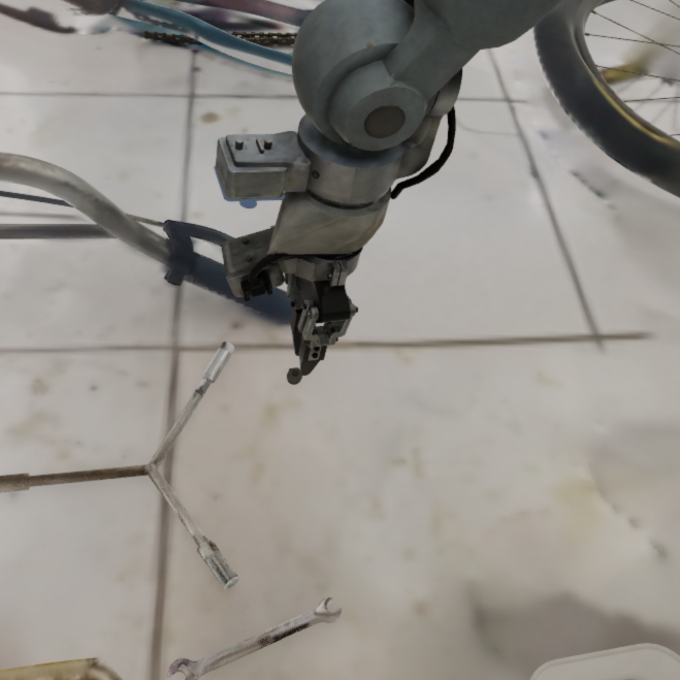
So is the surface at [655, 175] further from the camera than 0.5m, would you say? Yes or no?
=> Yes.
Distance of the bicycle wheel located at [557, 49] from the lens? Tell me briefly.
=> It's roughly 1.032m from the lens.
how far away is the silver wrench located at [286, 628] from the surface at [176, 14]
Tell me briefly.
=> I'd say 0.742m.
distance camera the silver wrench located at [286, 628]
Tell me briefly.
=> Maybe 0.612m.
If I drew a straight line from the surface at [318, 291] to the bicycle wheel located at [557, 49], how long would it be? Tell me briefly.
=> Around 0.603m, point to point.
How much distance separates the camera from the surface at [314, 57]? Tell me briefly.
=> Roughly 0.486m from the viewpoint.
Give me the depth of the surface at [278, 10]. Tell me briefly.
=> It's 1.081m away.
